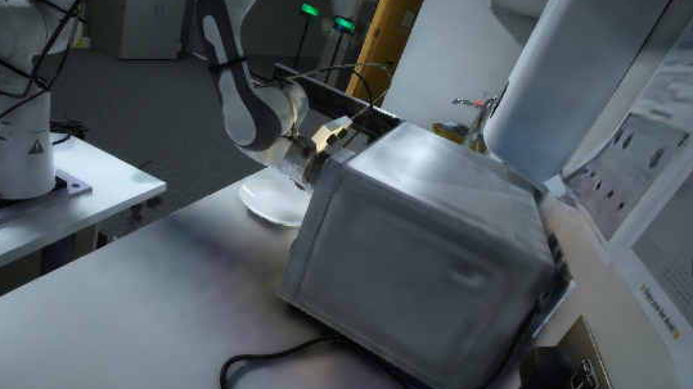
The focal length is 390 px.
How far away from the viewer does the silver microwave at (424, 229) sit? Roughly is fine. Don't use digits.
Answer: nineteen inches
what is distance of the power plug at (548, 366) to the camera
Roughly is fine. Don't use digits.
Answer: fifteen inches
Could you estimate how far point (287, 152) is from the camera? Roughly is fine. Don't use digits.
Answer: twenty-nine inches
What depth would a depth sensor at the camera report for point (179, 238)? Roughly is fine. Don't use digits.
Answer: twenty-six inches
